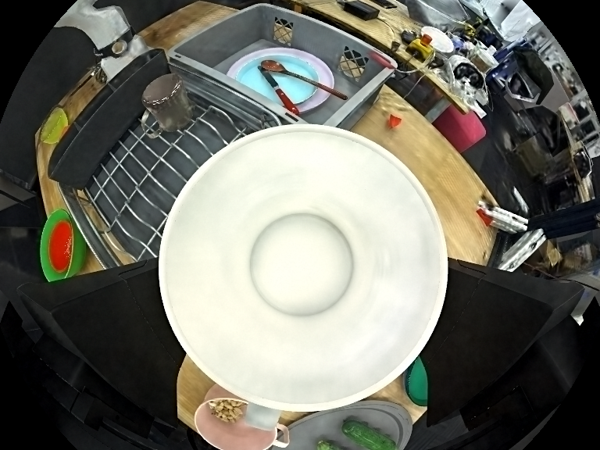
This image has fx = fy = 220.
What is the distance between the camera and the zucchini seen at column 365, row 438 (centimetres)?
About 25.8 centimetres
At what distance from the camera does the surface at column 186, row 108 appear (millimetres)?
About 303 millimetres
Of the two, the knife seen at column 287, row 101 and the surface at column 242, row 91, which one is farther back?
The knife seen at column 287, row 101
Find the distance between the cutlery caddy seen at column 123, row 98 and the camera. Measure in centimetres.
About 24.8 centimetres
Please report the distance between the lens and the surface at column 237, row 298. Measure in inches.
About 3.4 inches
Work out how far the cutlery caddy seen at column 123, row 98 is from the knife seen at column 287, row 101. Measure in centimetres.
About 31.4 centimetres
